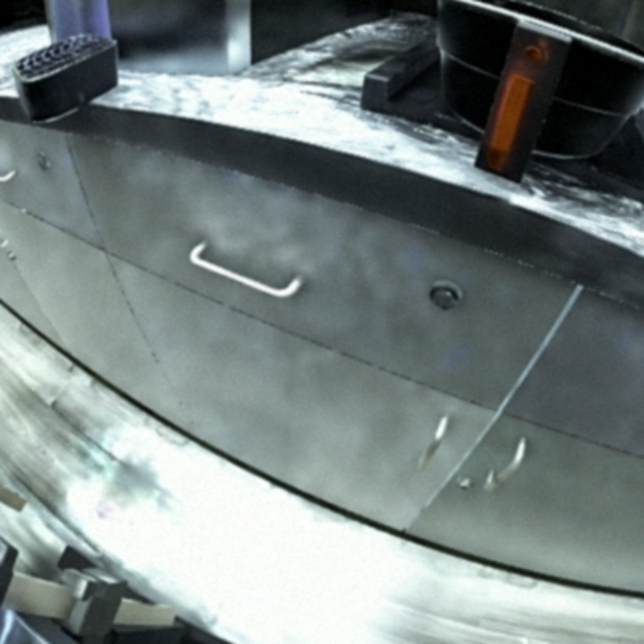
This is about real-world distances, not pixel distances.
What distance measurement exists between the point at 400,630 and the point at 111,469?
73.9 centimetres

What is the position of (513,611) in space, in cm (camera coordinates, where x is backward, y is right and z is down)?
(-68.5, 38.2, 63.3)

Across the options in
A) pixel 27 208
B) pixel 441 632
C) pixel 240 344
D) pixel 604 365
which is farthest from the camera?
pixel 441 632

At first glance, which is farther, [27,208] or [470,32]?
[27,208]

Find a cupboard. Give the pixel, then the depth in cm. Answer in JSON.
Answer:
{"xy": [579, 528], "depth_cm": 47.4}

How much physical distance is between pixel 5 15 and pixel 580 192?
1830 millimetres

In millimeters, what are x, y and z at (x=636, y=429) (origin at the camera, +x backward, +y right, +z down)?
(-283, 269, 99)

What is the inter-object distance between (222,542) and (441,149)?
866 millimetres

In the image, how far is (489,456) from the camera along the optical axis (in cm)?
41.8

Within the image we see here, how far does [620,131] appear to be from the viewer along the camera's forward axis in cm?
25.9

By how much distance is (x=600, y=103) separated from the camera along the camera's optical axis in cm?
16.6

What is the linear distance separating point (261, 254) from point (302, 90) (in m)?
0.137

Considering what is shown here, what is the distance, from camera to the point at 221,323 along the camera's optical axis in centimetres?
46.2

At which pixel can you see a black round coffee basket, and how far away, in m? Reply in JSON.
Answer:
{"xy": [505, 75], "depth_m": 0.150}

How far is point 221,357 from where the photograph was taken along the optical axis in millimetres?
529

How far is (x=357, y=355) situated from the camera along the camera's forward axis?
0.383 m

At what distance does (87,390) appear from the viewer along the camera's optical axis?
102.6cm

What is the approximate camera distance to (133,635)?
16.47 inches

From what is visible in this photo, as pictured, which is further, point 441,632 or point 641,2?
point 441,632
